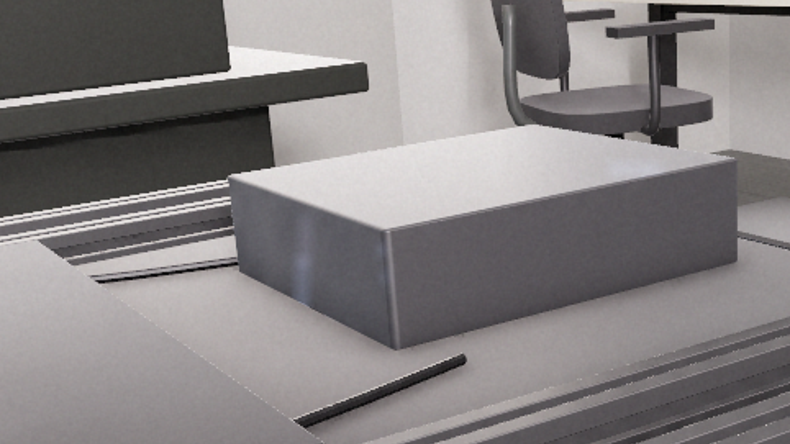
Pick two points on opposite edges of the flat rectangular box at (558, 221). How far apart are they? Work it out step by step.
Physical span ≈ 32.9 cm
Edges: (244, 274), (737, 191)
Span in the image = sqrt((737 - 244)^2 + (274 - 191)^2) = 500 px
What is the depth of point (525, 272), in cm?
72.1
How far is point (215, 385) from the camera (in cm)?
57.8
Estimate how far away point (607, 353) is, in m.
0.662
